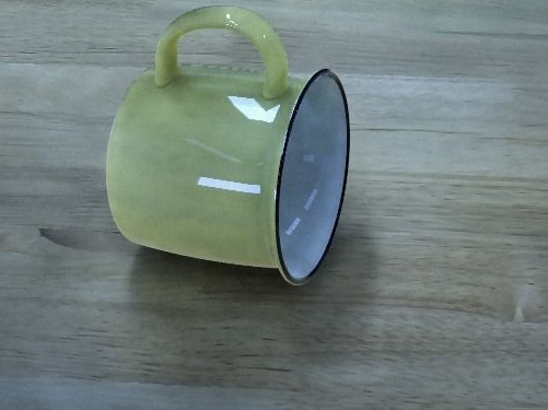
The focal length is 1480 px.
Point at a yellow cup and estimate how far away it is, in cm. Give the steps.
Pixel: (270, 177)
Edges: (203, 258), (265, 19)
Size in pixels = sqrt((265 - 203)^2 + (258 - 19)^2) = 247 px
Physical size: about 11.0 cm
Distance = focal length * physical size / size in pixels = 1480 * 11.0 / 247 = 65.9 cm
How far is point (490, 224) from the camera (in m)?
0.701
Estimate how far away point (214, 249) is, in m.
0.644
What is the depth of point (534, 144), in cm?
75.6
